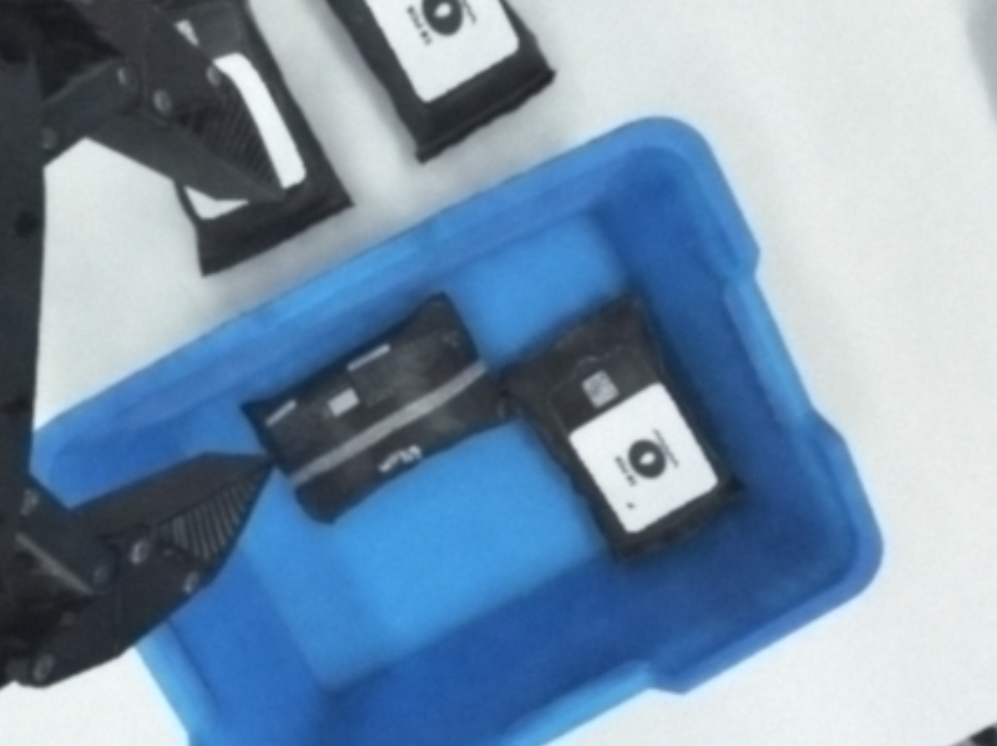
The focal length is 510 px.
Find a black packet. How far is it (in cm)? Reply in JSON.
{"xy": [363, 394], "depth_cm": 25.1}
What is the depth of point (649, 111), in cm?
28.8
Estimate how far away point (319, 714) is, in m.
0.284
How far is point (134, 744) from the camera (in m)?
0.298
